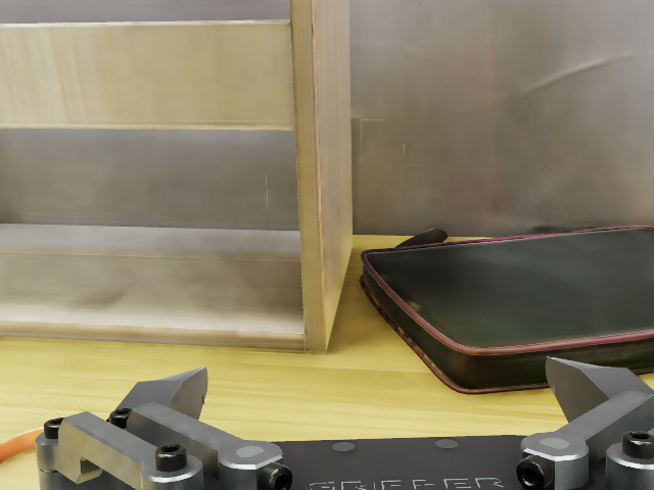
How far is the wooden rack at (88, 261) laterally from where the fingertips are? In centimeters, please. Digits only. Count right as positive.
Answer: -21
How far is the surface at (446, 249) laterally from where the fingertips are? In centimeters, please. Digits only. Use signs: + is right.
Answer: 7
How far is the surface at (227, 75) laterally from where the fingertips are? In centimeters, please. Digits only. Count right as positive.
Answer: -7
How far is the surface at (645, 330) laterally from where the fingertips are? In centimeters, please. Digits only. Positive means right.
Answer: 18
How far must the end effector move forward until its tips are level with the wooden rack? In centimeters, please. Digits only.
Answer: 34
how far forward along the approach axis is the surface at (645, 330) relative to the finger tips
In centimeters, please. Digits only.
Answer: 20
How far ahead of the fingertips is the surface at (227, 75), measured along the gripper's pointing direction? In centimeters, please. Digits only.
Answer: 18
